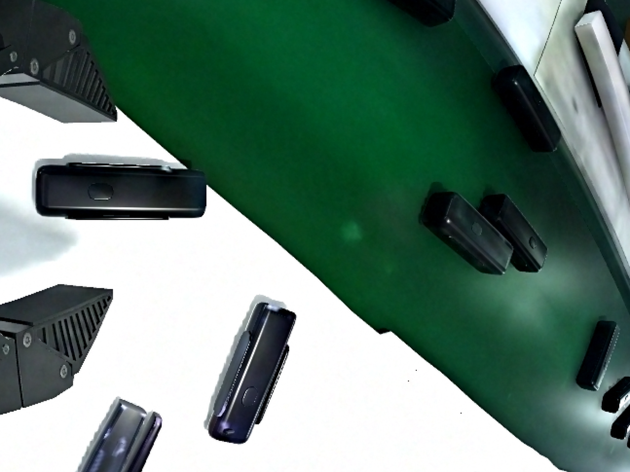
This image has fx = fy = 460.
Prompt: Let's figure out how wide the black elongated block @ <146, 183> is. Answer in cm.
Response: 3.0

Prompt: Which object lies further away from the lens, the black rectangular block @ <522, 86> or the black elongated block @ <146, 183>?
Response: black rectangular block

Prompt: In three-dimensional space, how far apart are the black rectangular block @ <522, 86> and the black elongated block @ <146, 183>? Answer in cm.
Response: 34.7

